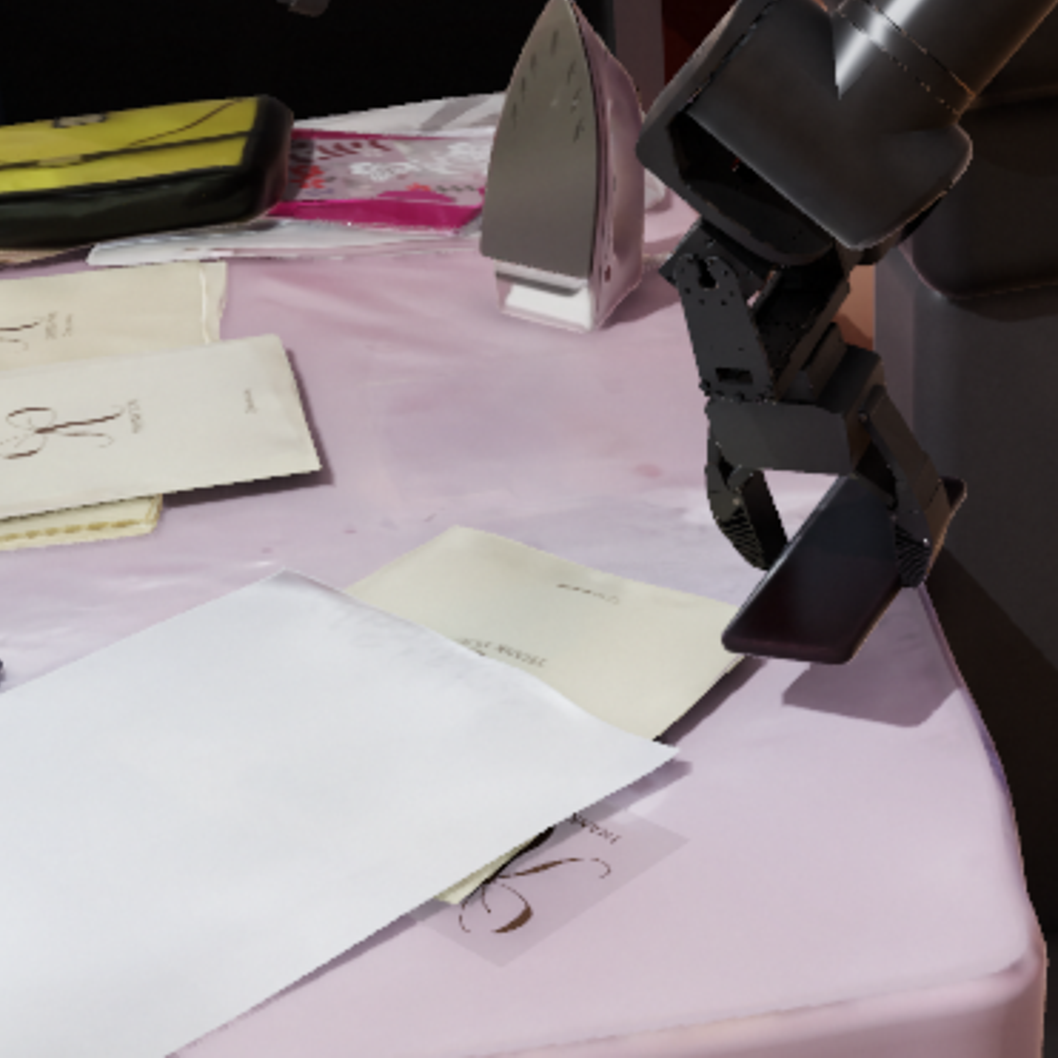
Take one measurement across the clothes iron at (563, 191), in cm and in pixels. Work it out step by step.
Real size ≈ 23.8 cm
Endpoints: (533, 26), (589, 333)
Size in the image = √((589 - 533)² + (333 - 26)²) = 312 px
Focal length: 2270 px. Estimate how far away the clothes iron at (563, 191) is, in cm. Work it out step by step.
Depth = focal length · real size / size in the image = 2270 · 23.8 / 312 = 173.2 cm
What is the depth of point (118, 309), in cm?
182.2
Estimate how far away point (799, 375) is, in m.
1.145
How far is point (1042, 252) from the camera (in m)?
1.581
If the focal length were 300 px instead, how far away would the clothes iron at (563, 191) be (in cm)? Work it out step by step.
Depth = focal length · real size / size in the image = 300 · 23.8 / 312 = 22.9 cm
